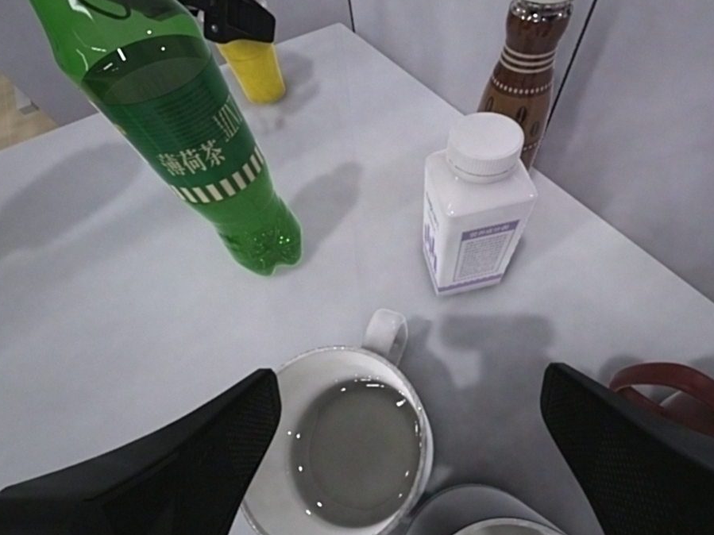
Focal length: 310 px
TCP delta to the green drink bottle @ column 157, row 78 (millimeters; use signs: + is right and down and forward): -108, -115, 56
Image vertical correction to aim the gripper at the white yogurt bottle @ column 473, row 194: up
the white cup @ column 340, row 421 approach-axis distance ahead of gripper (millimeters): 56
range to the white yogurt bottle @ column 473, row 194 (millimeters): 172
